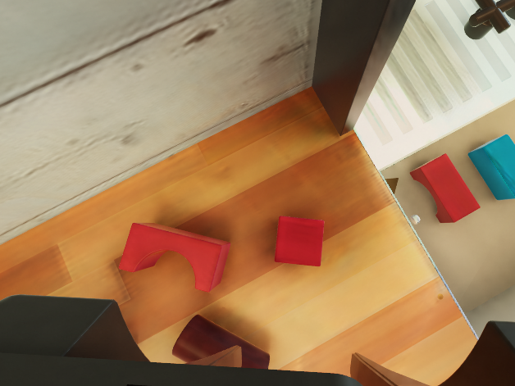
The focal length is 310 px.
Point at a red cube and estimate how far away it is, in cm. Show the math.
Pixel: (302, 242)
Edge pixels: (276, 238), (322, 243)
Span in the image = √((322 − 276)² + (243 − 238)²) = 46 px
Actual span ≈ 2.9 cm
Distance from the camera = focal length × actual span ÷ span in the image = 310 × 2.9 ÷ 46 = 19.5 cm
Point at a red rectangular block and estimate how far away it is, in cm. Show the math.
Pixel: (454, 204)
Edge pixels: (427, 162), (462, 217)
Span in the image = √((462 − 427)² + (217 − 162)²) = 65 px
Actual span ≈ 6.0 cm
Distance from the camera = focal length × actual span ÷ span in the image = 310 × 6.0 ÷ 65 = 28.6 cm
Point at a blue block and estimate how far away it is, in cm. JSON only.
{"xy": [497, 170], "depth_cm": 29.3}
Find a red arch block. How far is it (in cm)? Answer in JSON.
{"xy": [136, 253], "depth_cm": 19.2}
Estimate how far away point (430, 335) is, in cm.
21.1
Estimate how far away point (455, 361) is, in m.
0.21
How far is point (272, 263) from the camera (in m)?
0.22
